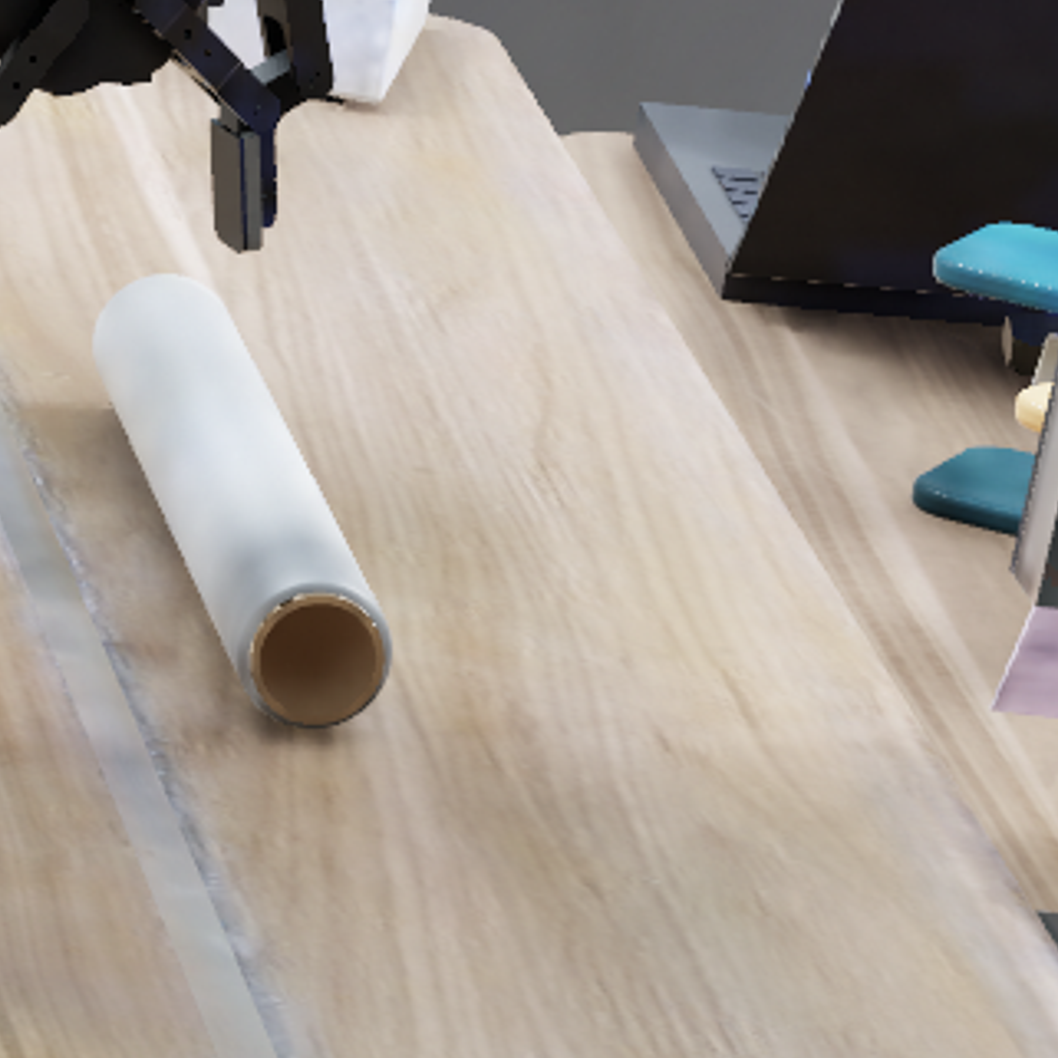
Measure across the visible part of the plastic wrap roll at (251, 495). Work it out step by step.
Physical size ≈ 4.6 cm
Edges: (174, 534), (307, 468)
Size in pixels = sqrt((307 - 174)^2 + (534 - 468)^2) = 148 px
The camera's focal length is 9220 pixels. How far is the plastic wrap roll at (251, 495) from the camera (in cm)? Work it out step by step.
Distance from the camera = focal length * physical size / size in pixels = 9220 * 4.6 / 148 = 286.6 cm
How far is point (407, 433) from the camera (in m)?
3.06
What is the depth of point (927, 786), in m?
2.78
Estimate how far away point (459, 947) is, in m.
2.58
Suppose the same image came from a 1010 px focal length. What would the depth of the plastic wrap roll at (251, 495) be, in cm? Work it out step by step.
Distance from the camera = focal length * physical size / size in pixels = 1010 * 4.6 / 148 = 31.4 cm
